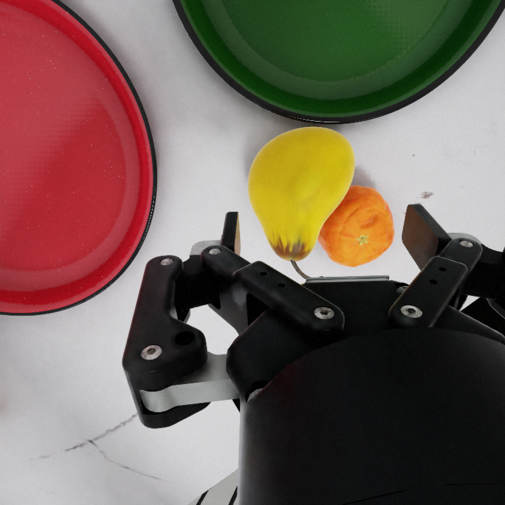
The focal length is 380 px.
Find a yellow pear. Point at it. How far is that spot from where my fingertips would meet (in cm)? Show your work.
Where the fingertips would meet: pixel (318, 214), depth: about 20.5 cm
Yellow pear: pixel (296, 192), depth: about 23.5 cm
Forward = object depth - fingertip depth = 23.5 - 20.5 = 3.0 cm
Right of the fingertips: about -0.8 cm
Down from the fingertips: about -1.7 cm
Straight-line distance = sqrt(forward^2 + right^2 + down^2) = sqrt(3.0^2 + (-0.8)^2 + (-1.7)^2) = 3.5 cm
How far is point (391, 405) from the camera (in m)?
0.063
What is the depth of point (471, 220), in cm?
31.3
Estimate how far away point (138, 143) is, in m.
0.287
